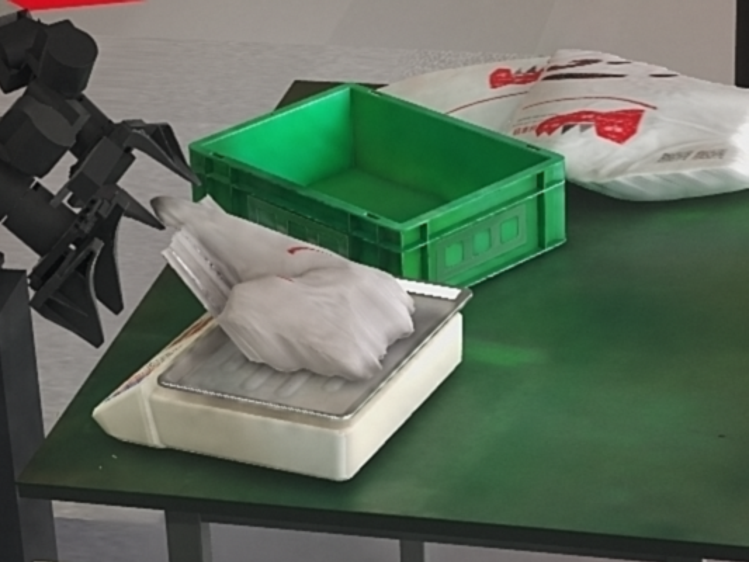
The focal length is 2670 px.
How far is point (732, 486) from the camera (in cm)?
280.8
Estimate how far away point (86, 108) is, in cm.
295.8
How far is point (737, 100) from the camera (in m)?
3.620
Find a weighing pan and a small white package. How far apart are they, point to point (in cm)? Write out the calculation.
Weighing pan: pixel (221, 358), depth ≈ 295.0 cm
Small white package: pixel (318, 328), depth ≈ 289.6 cm
Gap in the image plane ≈ 11.2 cm
Depth gap = 295.0 - 289.6 = 5.4 cm
Straight-line distance = sqrt(gap in the image plane^2 + depth gap^2) = sqrt(11.2^2 + 5.4^2) = 12.4 cm
